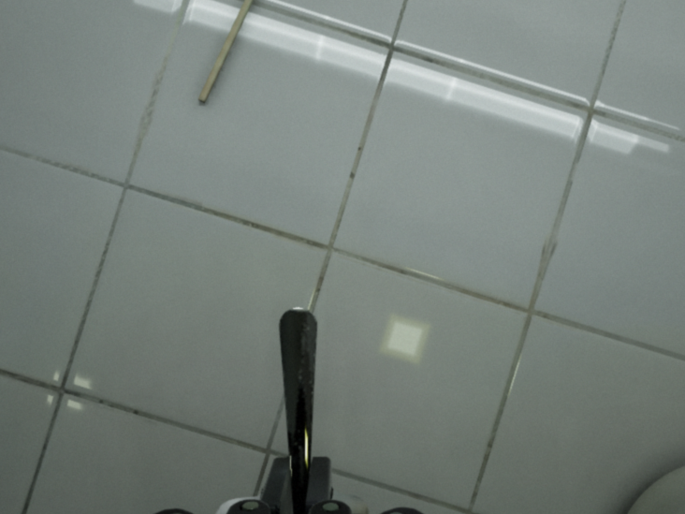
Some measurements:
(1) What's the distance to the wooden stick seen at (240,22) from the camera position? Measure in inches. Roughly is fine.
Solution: 11 in
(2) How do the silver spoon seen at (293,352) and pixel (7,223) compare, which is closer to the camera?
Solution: The silver spoon seen at (293,352)
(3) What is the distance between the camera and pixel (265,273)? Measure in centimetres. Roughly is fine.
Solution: 28 cm
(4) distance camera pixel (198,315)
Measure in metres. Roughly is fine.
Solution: 0.28 m
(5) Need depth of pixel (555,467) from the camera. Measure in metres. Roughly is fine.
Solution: 0.28 m
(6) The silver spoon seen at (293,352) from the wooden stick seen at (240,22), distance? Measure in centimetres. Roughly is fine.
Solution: 18 cm
